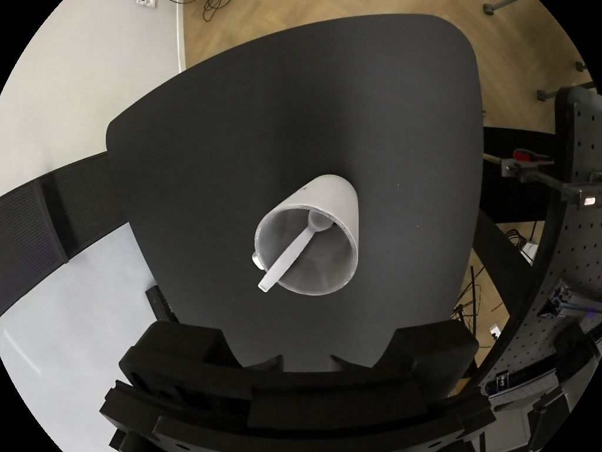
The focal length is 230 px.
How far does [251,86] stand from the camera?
245 mm

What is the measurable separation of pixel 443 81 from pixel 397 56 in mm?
58

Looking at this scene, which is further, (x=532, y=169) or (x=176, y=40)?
(x=176, y=40)

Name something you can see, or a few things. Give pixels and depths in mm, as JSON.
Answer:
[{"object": "white spoon", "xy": [284, 262], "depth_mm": 203}]

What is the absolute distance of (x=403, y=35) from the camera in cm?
16.9

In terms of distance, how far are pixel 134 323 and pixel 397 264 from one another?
1.078 m

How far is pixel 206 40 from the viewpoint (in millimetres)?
852

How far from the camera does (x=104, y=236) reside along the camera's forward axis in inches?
25.88

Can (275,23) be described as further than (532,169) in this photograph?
Yes

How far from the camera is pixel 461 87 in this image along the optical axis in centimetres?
17.6

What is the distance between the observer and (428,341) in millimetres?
39

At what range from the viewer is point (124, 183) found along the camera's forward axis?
0.396m

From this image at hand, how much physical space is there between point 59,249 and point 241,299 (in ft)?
2.240

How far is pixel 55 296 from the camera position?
42.3 centimetres

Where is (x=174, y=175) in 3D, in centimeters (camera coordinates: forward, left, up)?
(34.2, 21.8, 8.7)

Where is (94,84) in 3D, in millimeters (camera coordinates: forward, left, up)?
(496, 819, 560)

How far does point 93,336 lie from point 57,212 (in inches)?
19.46
